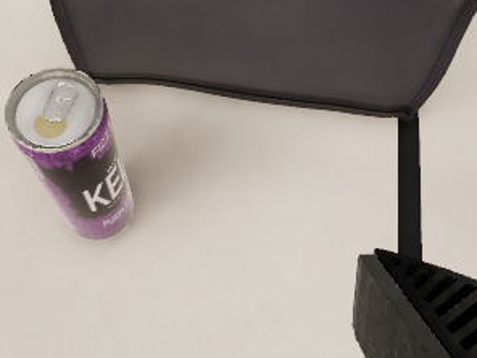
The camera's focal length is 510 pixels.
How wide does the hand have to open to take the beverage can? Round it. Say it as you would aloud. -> five centimetres
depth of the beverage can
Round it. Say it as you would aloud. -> twenty-seven centimetres
